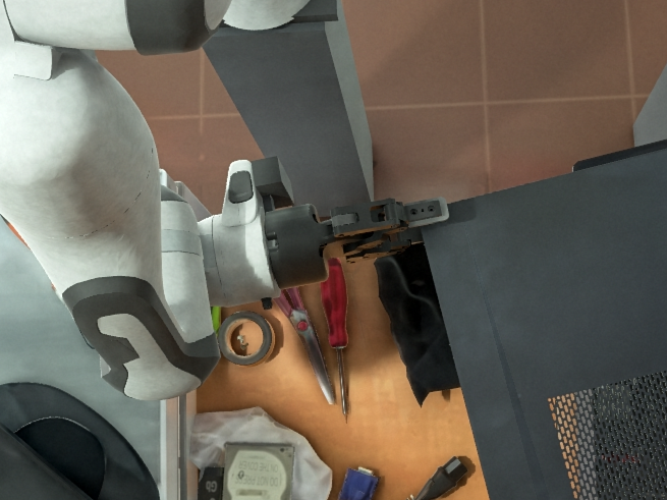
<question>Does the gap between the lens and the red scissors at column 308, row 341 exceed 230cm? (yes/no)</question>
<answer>no</answer>
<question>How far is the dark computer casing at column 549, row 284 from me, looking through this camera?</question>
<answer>101.0cm</answer>
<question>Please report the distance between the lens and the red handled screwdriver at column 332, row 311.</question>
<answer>118.6cm</answer>
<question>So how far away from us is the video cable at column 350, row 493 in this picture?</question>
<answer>115.4cm</answer>
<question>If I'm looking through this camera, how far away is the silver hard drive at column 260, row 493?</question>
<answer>114.9cm</answer>
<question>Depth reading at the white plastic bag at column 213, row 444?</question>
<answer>116.7cm</answer>
